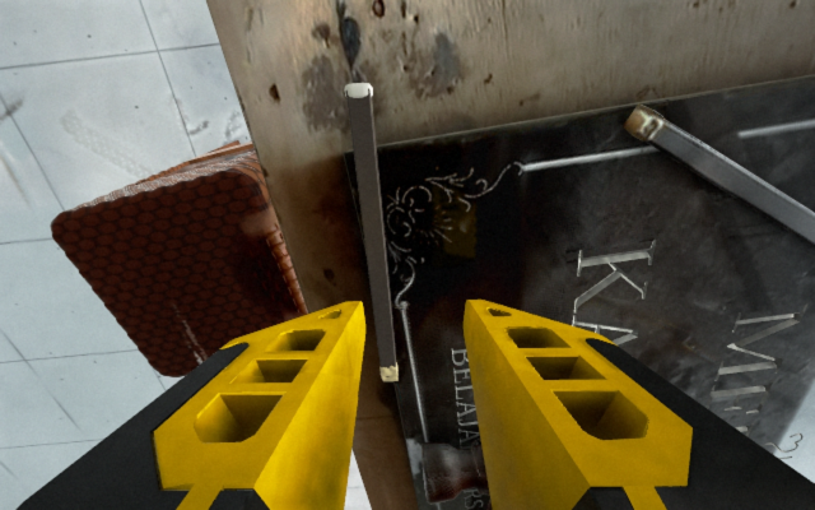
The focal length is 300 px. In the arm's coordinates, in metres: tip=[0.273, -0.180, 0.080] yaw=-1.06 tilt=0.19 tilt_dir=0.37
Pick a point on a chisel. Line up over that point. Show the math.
Chisel: pixel (383, 307)
Where the gripper would land: (410, 268)
Offset right in the image ≈ -0.013 m
Offset up in the image ≈ -0.017 m
Image right, in the arm's axes = (cos(yaw), sin(yaw)) = (cos(-1.06), sin(-1.06)) = (0.489, -0.872)
Image up, in the arm's axes = (-sin(yaw), cos(yaw)) = (0.872, 0.489)
Move = offset right × image right + offset up × image up = -0.013 × (0.489, -0.872) + (-0.017) × (0.872, 0.489) = (-0.021, 0.003) m
New position = tip + move = (0.273, -0.180) + (-0.021, 0.003) = (0.252, -0.177) m
Length of the move = √((-0.021)² + 0.003²) = 0.021 m
Lined up before the move (within 0.02 m)? 0.021 ≥ 0.02, so no
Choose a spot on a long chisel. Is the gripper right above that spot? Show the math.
Long chisel: pixel (703, 162)
Where the gripper would land: (410, 268)
Offset right in the image ≈ 0.110 m
Offset up in the image ≈ 0.043 m
Image right, in the arm's axes = (cos(yaw), sin(yaw)) = (cos(-1.06), sin(-1.06)) = (0.489, -0.872)
Image up, in the arm's axes = (-sin(yaw), cos(yaw)) = (0.872, 0.489)
Move = offset right × image right + offset up × image up = 0.110 × (0.489, -0.872) + 0.043 × (0.872, 0.489) = (0.091, -0.075) m
New position = tip + move = (0.273, -0.180) + (0.091, -0.075) = (0.364, -0.255) m
Length of the move = √(0.091² + (-0.075)²) = 0.118 m
Lined up (within 0.02 m)? 0.118 ≥ 0.02, so no
